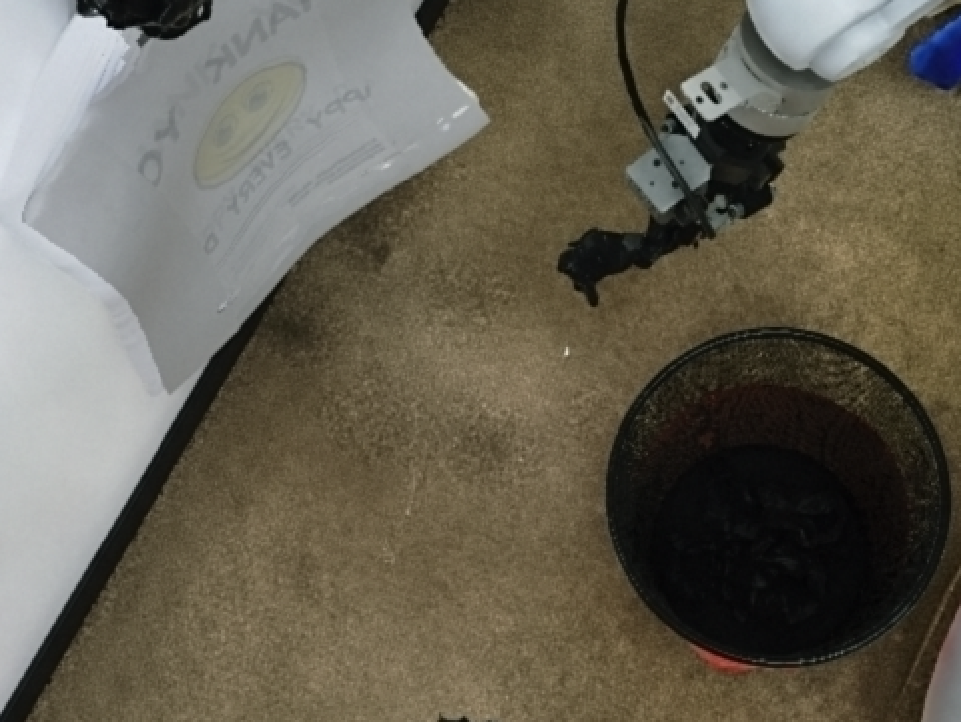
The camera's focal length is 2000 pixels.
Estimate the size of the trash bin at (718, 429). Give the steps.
True size ≈ 23.6 cm
Edges: (700, 343), (855, 652)
Size in pixels = sqrt((855 - 700)^2 + (652 - 343)^2) = 346 px
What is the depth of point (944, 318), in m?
1.681
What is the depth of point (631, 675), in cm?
161.3
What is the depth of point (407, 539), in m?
1.652
